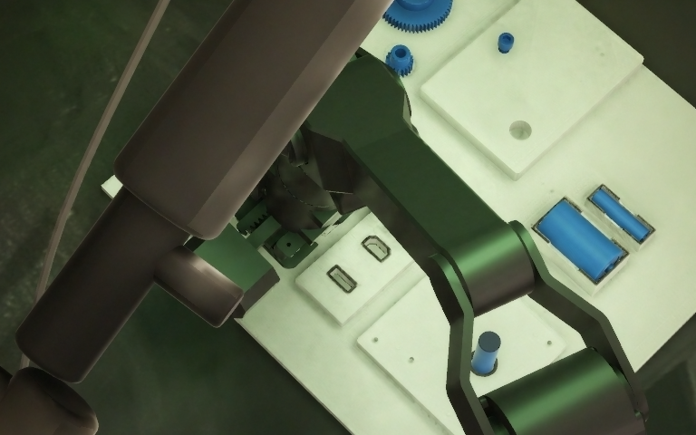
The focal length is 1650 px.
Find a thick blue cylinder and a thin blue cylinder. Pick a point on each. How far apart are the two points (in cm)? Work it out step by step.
Thick blue cylinder: pixel (601, 256), depth ≈ 121.5 cm
Thin blue cylinder: pixel (606, 205), depth ≈ 125.4 cm
Difference across the image ≈ 3.9 cm
Depth difference = 125.4 - 121.5 = 3.9 cm
Distance = √(difference across the image² + depth difference²) = √(3.9² + 3.9²) = 5.5 cm
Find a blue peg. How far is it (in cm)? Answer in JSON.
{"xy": [480, 361], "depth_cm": 118.0}
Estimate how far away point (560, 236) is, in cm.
122.6
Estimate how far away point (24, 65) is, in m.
1.31
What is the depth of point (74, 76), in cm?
130.7
